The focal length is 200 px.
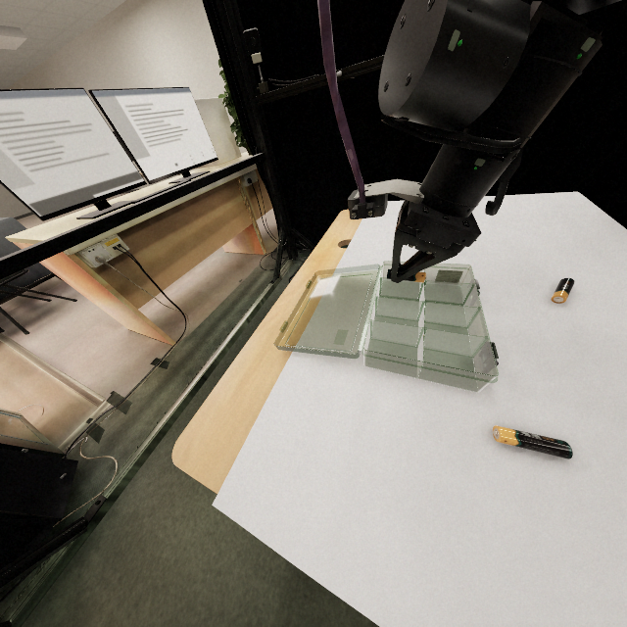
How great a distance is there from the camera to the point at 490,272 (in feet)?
1.131

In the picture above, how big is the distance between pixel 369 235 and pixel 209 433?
522 millimetres

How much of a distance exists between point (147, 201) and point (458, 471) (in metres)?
1.055

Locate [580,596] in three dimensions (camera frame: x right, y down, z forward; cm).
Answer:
(17.3, 18.3, 12.8)

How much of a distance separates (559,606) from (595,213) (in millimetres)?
654

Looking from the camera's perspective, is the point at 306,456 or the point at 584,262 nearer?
the point at 306,456

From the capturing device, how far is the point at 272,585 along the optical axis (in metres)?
0.580

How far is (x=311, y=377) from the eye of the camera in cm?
26.6

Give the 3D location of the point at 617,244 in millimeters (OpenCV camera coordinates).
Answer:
(524, -119, 340)

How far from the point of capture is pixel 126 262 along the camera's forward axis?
1.040 m

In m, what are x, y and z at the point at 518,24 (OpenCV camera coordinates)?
(0.111, -0.156, 0.107)

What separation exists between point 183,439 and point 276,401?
13.4 cm

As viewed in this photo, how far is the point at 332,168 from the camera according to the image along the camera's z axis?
1346mm

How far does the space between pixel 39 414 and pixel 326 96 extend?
243.6cm

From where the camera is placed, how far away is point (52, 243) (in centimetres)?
53.0

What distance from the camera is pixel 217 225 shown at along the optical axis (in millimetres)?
1485

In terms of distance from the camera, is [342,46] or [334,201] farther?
[334,201]

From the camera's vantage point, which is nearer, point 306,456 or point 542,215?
point 306,456

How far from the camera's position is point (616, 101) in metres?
0.813

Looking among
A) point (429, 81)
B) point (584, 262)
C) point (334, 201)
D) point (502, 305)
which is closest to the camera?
point (429, 81)

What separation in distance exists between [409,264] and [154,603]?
3.821ft

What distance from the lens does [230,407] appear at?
0.278 meters

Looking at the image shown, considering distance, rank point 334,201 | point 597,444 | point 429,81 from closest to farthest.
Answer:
point 429,81
point 597,444
point 334,201
